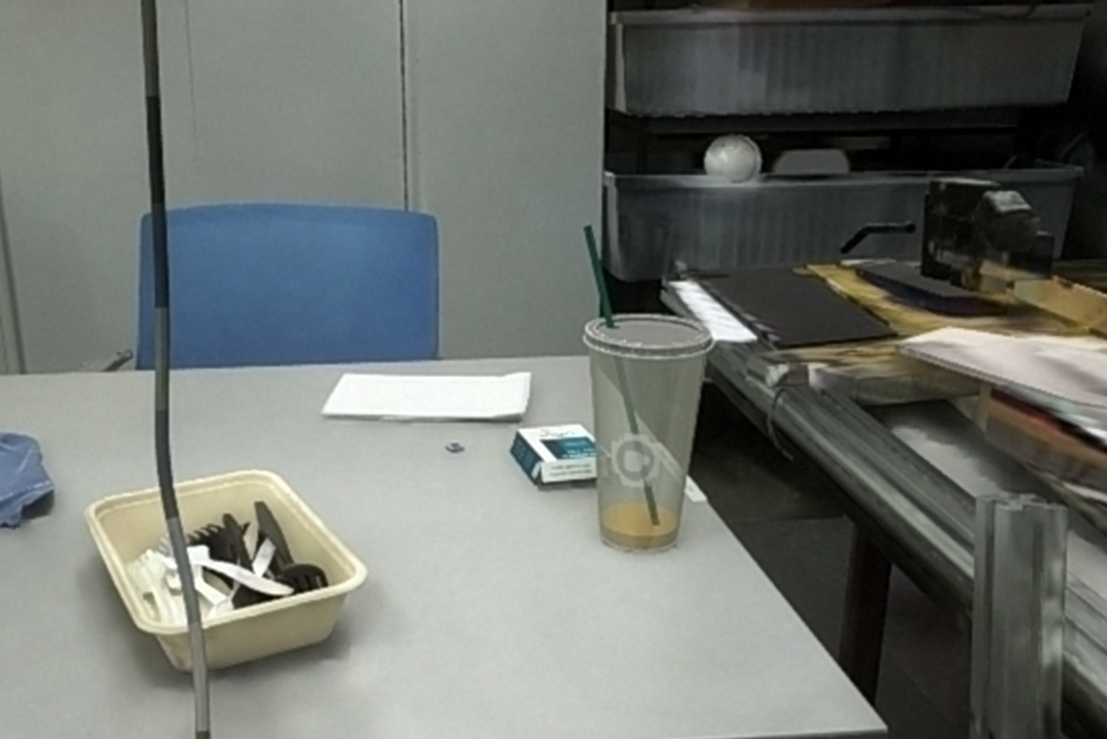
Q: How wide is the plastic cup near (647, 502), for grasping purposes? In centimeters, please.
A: About 7.1 centimeters.
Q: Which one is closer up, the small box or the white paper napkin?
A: The small box.
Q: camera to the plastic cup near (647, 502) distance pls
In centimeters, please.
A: About 84.9 centimeters.
